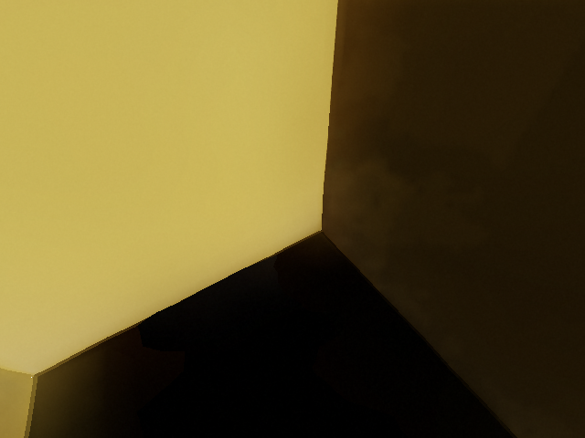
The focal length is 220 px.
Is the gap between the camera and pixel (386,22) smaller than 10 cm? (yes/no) no
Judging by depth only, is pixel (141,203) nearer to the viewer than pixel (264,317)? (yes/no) yes
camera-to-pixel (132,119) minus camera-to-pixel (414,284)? -9.5 cm
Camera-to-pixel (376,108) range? 25.4 cm
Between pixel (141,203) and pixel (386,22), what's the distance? 32.2 cm
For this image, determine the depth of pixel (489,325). 23.4 cm
